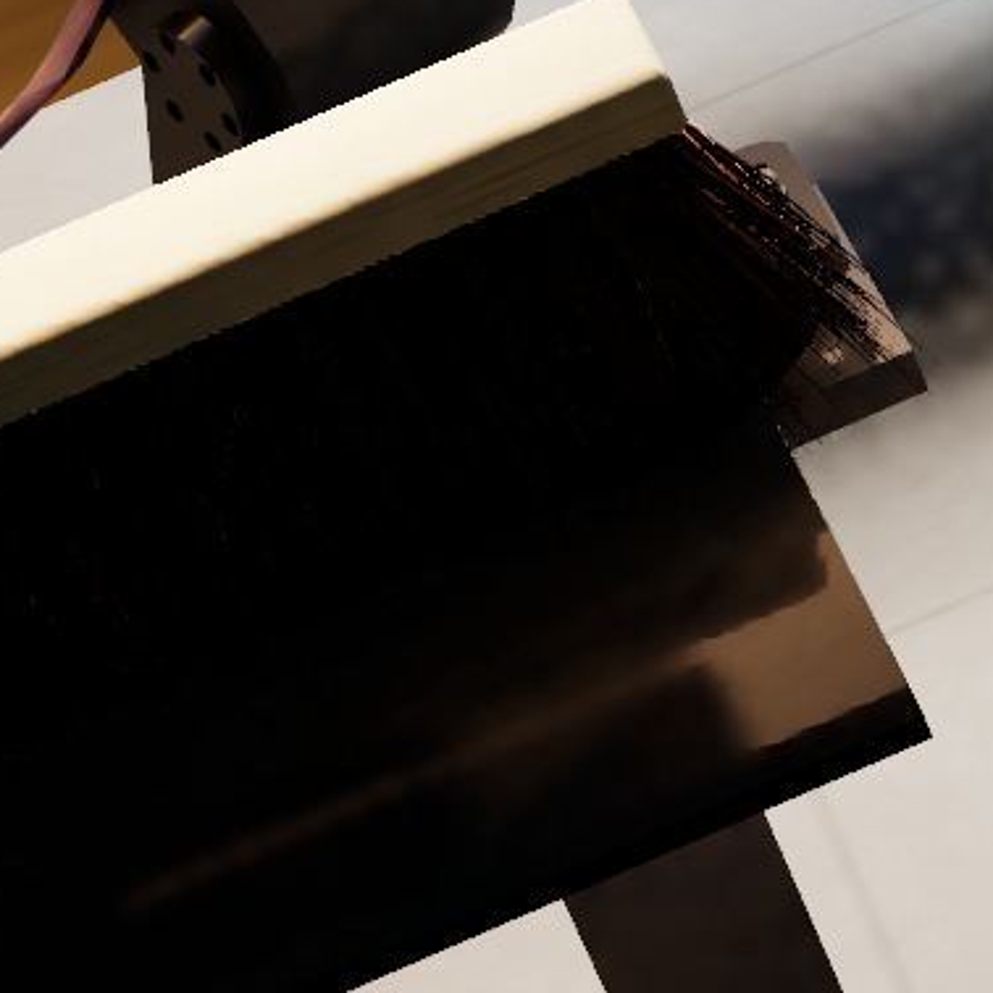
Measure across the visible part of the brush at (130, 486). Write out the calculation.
Real size ≈ 6.9 cm
Endpoints: (25, 244), (209, 667)
Size in pixels = √((209 - 25)² + (667 - 244)²) = 461 px
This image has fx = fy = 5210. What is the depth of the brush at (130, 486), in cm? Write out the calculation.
Distance from the camera = focal length × real size / size in pixels = 5210 × 6.9 / 461 = 78.0 cm
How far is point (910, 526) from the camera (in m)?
2.450
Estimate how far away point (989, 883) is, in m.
2.181
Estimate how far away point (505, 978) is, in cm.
225.5
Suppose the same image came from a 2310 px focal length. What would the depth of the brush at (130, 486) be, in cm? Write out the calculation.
Distance from the camera = focal length × real size / size in pixels = 2310 × 6.9 / 461 = 34.6 cm
